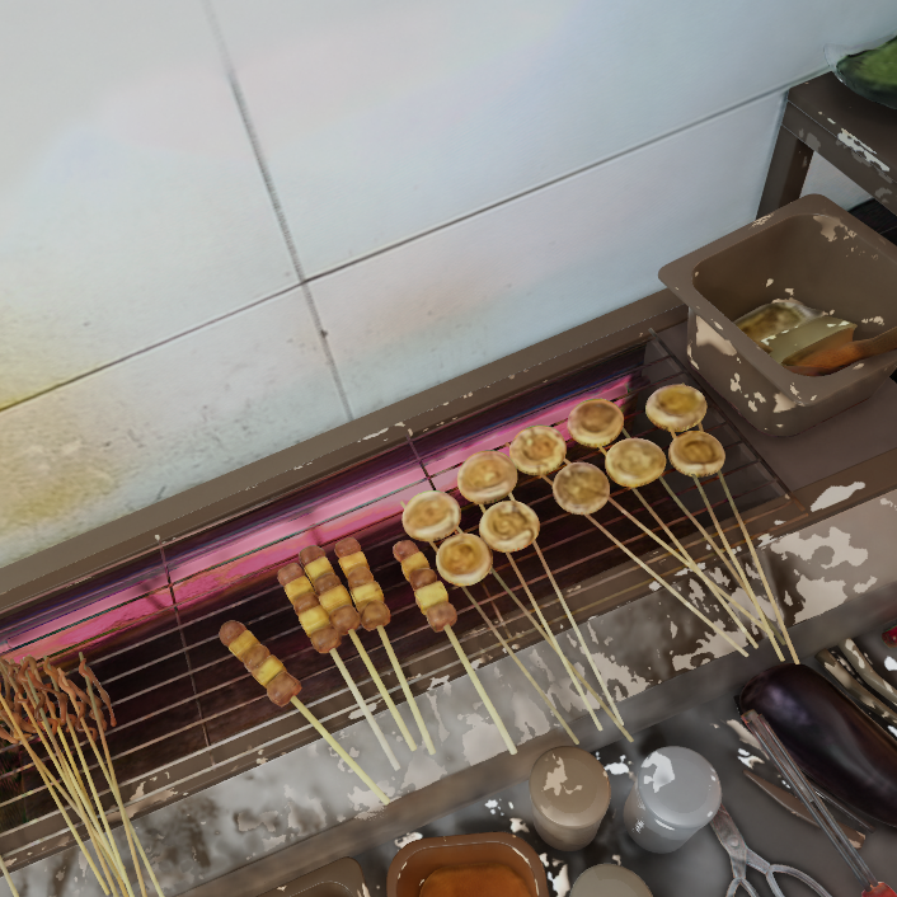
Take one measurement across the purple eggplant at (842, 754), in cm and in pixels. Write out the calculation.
True size: about 7.3 cm
Endpoints: (817, 782), (873, 720)
Size in the image = sqrt((873 - 817)^2 + (782 - 720)^2) = 84 px
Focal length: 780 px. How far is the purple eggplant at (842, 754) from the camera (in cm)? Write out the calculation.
Depth = focal length * true size / size in the image = 780 * 7.3 / 84 = 67.8 cm
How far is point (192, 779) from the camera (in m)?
0.594
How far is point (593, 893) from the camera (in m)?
0.566
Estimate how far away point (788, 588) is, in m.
0.615
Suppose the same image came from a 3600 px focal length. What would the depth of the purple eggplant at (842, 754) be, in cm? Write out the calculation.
Depth = focal length * true size / size in the image = 3600 * 7.3 / 84 = 312.9 cm
